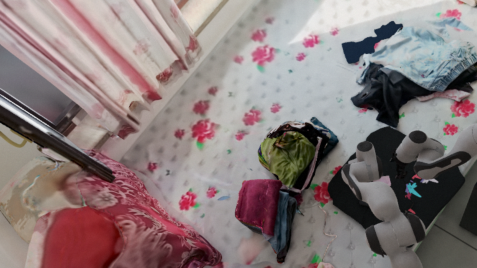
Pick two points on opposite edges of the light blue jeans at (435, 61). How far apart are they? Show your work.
Real span ~ 48.0 cm
Opposite edges: (383, 45), (464, 70)
Span in the image = sqrt((464 - 383)**2 + (70 - 45)**2) = 85 px
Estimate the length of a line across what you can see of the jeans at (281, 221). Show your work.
Real span ~ 30.9 cm
Opposite edges: (274, 251), (288, 193)
Span in the image = sqrt((288 - 274)**2 + (251 - 193)**2) = 60 px
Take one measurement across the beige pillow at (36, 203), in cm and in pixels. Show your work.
Real span ~ 44.7 cm
Opposite edges: (15, 230), (74, 157)
Span in the image = sqrt((74 - 15)**2 + (230 - 157)**2) = 94 px
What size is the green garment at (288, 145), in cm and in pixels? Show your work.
Real span ~ 28.8 cm
Opposite edges: (277, 175), (296, 127)
Span in the image = sqrt((296 - 277)**2 + (175 - 127)**2) = 52 px
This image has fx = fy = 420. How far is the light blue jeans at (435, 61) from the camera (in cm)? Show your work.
Distance from the camera = focal length * real span / span in the image = 420 * 48.0 / 85 = 237.2 cm
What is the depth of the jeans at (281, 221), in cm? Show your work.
Distance from the camera = focal length * real span / span in the image = 420 * 30.9 / 60 = 216.3 cm
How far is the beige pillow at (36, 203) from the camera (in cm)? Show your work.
Distance from the camera = focal length * real span / span in the image = 420 * 44.7 / 94 = 199.7 cm
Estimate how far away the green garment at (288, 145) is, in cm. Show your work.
Distance from the camera = focal length * real span / span in the image = 420 * 28.8 / 52 = 232.6 cm
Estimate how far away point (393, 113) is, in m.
2.404
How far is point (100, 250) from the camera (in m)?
1.924
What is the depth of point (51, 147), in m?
2.001
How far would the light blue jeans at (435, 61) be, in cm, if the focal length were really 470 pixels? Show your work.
Distance from the camera = focal length * real span / span in the image = 470 * 48.0 / 85 = 265.4 cm
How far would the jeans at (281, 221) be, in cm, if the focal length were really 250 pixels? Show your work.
Distance from the camera = focal length * real span / span in the image = 250 * 30.9 / 60 = 128.8 cm
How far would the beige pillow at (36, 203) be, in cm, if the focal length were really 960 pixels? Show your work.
Distance from the camera = focal length * real span / span in the image = 960 * 44.7 / 94 = 456.5 cm
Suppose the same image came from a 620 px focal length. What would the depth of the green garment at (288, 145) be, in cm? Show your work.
Distance from the camera = focal length * real span / span in the image = 620 * 28.8 / 52 = 343.4 cm
